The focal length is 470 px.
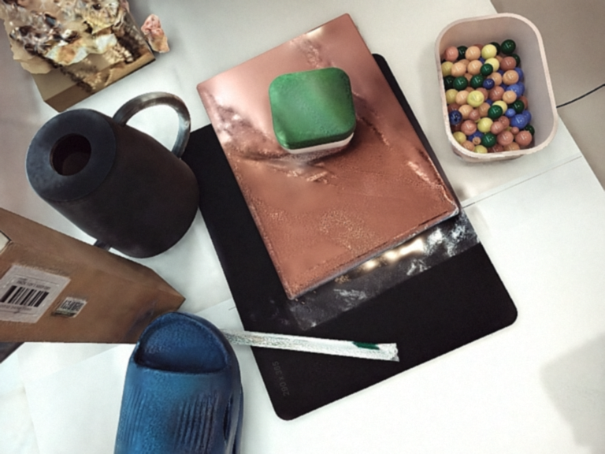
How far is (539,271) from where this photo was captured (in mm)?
527

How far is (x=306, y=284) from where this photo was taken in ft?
1.765

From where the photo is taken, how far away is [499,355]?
0.511 m

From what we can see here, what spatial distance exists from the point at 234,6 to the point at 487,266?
46.9 cm

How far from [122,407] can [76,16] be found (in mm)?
462

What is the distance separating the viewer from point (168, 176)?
0.498 meters

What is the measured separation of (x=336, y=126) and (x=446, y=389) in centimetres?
30.9

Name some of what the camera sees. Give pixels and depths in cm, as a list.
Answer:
- sponge (316, 103): 53.3 cm
- blue slipper (166, 364): 47.9 cm
- thin whitish strip (245, 336): 52.8 cm
- black container (80, 156): 51.1 cm

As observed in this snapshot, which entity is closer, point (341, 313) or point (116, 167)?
point (116, 167)

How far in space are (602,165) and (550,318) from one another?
0.992 meters

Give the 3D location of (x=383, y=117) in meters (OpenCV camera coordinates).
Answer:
(0.098, -0.133, 0.573)

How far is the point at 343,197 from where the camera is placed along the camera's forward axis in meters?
0.556

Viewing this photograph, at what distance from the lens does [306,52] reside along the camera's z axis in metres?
0.602

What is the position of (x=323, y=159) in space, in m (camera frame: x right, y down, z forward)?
(0.025, -0.081, 0.569)

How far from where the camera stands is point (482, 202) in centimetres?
55.1

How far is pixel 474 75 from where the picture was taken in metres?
0.556

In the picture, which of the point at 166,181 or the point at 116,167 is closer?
the point at 116,167

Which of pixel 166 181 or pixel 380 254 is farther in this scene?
pixel 380 254
